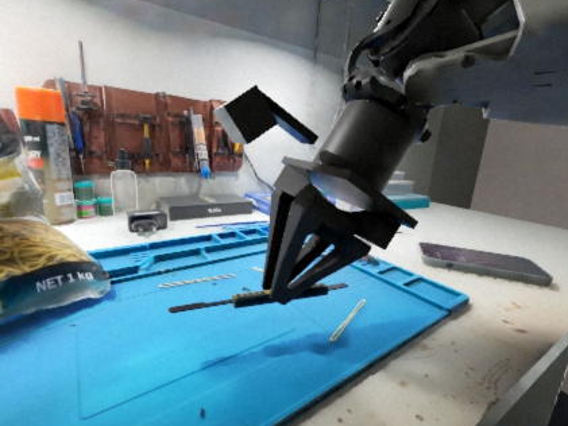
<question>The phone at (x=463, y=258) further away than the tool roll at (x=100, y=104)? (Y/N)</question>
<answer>N</answer>
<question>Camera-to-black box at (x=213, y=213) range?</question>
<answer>56.0 centimetres</answer>
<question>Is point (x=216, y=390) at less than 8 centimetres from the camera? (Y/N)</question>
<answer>N</answer>
